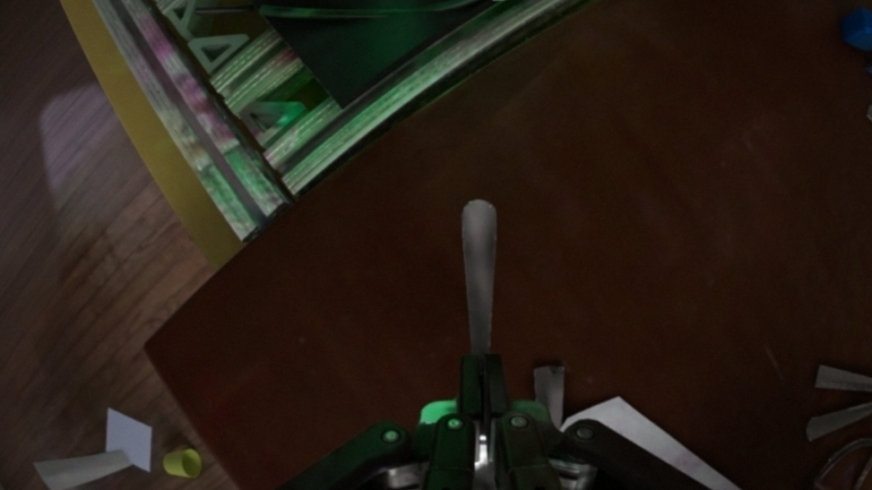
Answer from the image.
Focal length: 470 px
Which way should you move, and how far in each direction, so you point directly at the metal utensil near (x=827, y=424)?
Answer: 10.9 inches right; 4.1 inches down
What's the vertical misalignment between the gripper heading and the blue toy block, seen in the wrist cam?
Answer: 7.9 inches up
Determine the left-right offset of the blue toy block from the fingertips.
Answer: 12.9 inches right
Is the blue toy block still farther away than 10 inches along the line the tool tip is pointing?
Answer: nope
how far do I still have to push forward to be even with the metal utensil near (x=827, y=424)
Answer: approx. 2.4 inches
